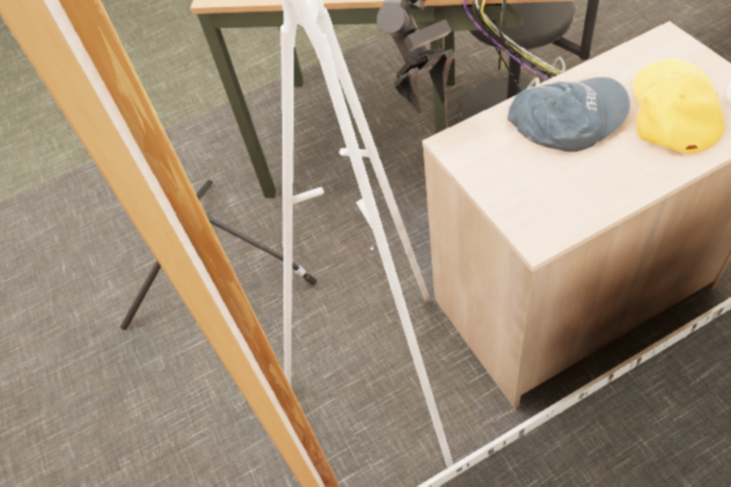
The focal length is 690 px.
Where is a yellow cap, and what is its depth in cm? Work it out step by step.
Position in the image: (674, 87)
Edge pixels: (639, 109), (720, 102)
Size in the image = √((720 - 639)² + (109 - 102)²) = 81 px
Actual size ≈ 16.8 cm
Depth = focal length × actual size / size in the image = 690 × 16.8 / 81 = 143.1 cm
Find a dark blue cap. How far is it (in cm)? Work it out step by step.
Position in the image: (570, 108)
Edge pixels: (511, 122), (630, 109)
Size in the image = √((630 - 511)² + (122 - 109)²) = 120 px
Actual size ≈ 25.0 cm
Depth = focal length × actual size / size in the image = 690 × 25.0 / 120 = 143.8 cm
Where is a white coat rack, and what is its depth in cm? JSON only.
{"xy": [305, 12], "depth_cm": 91.4}
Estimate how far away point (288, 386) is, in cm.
99.9
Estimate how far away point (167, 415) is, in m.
1.926
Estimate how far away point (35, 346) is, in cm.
211.4
